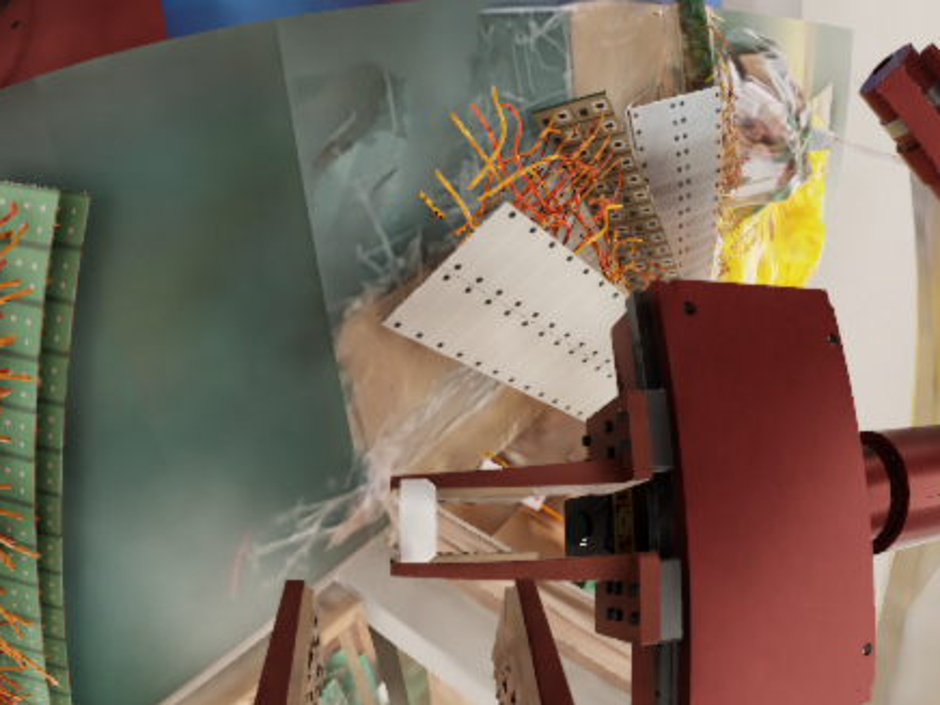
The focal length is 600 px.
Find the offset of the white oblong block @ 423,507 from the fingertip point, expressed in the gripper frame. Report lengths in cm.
right 0.4, then up 0.9, then forward 2.6
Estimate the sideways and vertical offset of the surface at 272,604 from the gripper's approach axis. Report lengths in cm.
left 7.3, then down 17.9
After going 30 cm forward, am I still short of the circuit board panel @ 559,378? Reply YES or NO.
NO
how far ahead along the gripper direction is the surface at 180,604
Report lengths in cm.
11.8
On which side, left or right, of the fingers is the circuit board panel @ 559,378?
right
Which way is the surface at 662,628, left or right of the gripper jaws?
right
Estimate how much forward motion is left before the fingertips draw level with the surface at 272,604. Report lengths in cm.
15.7
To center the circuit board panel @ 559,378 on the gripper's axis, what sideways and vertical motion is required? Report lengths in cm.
right 10.3, then down 7.8
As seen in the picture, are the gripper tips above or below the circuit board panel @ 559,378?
below
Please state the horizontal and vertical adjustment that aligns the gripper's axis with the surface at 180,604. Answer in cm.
left 11.1, then down 13.9
